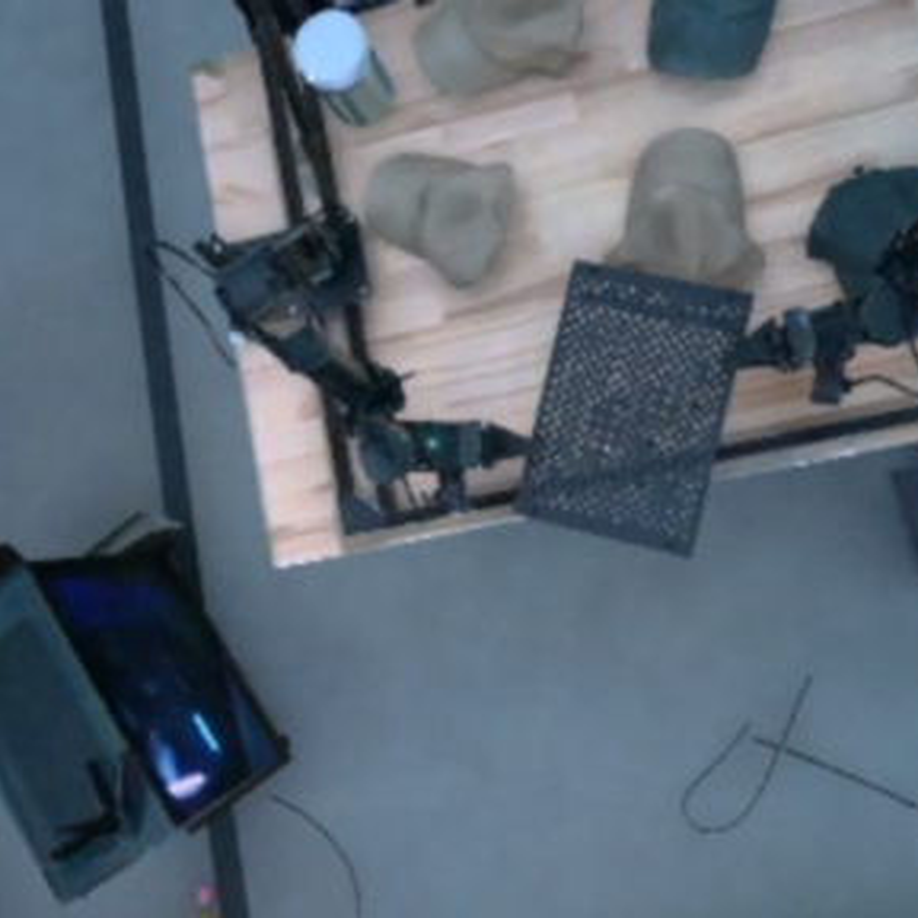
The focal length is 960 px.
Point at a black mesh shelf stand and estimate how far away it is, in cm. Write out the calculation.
Pixel: (709, 294)
Endpoints: (601, 535), (664, 277)
Span in the image = √((664 − 601)² + (535 − 277)²) = 266 px
True span ≈ 31.8 cm
Depth = focal length × true span / span in the image = 960 × 31.8 / 266 = 114.8 cm
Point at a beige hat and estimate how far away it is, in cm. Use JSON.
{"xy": [422, 221], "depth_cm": 130.6}
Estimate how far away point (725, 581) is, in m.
2.03
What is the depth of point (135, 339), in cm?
231.9
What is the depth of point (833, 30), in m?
1.26
